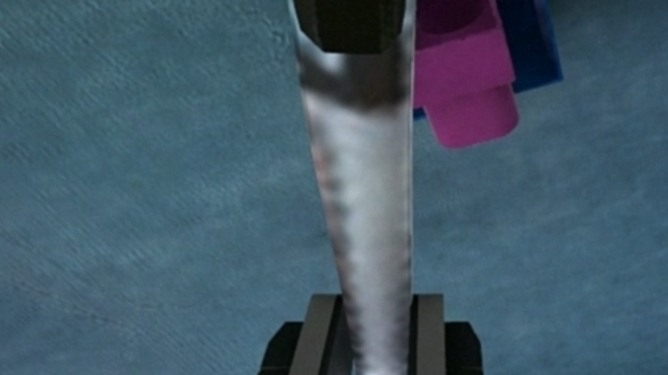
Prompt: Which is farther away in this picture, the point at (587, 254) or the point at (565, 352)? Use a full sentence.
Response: Of the point at (587, 254) and the point at (565, 352), the more remote from the camera is the point at (565, 352).

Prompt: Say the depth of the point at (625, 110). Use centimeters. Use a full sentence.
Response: From the look of it, the point at (625, 110) is 23.3 cm from the camera.

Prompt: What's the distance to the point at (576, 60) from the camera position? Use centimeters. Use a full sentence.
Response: The estimated depth of the point at (576, 60) from the camera is 22.3 cm.

